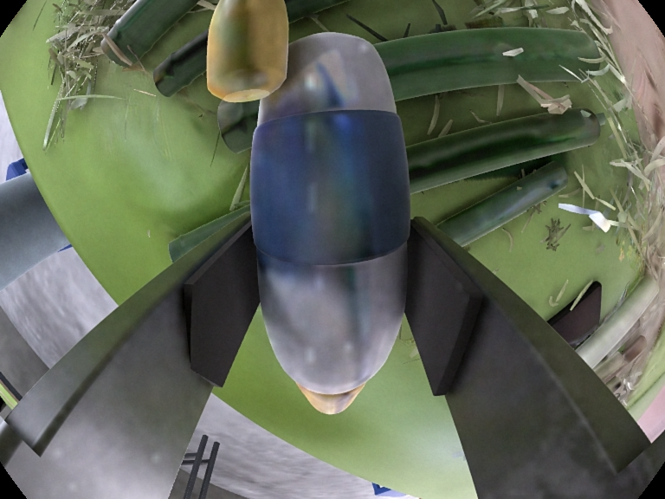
Input: The thin dark green bamboo tube at (x=171, y=82) and point (x=532, y=262): distance in centimetres?
Output: 28.6
Input: If I'm looking through this camera, how far away is the thin dark green bamboo tube at (x=171, y=82) in centimetres?
Output: 11.4
Input: How far away does the long dark green bamboo tube at (x=484, y=157) sit from the point where this was shot in centimetres?
Output: 12.6
Input: Under 20 centimetres from the camera, point (x=221, y=125)? (yes/no)
Output: Yes
Input: Estimate the distance between the camera and point (x=184, y=206). Answer in centimetres.
Output: 16.4
Input: Compute the norm of the vector from point (x=530, y=63) to the long dark green bamboo tube at (x=484, y=157). Answer in centimetres.
Output: 6.4
Input: Estimate, in the real 3D scene, the distance from point (x=221, y=125) to point (x=127, y=268). Answer in centimetres.
Output: 15.8
